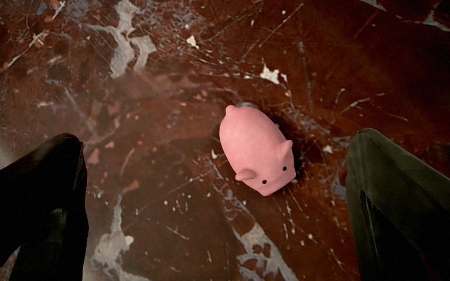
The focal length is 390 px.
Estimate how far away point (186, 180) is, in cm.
21.7
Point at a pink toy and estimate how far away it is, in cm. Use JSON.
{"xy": [261, 160], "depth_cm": 18.9}
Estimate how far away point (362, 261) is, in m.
0.084
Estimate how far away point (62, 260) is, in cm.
7.9
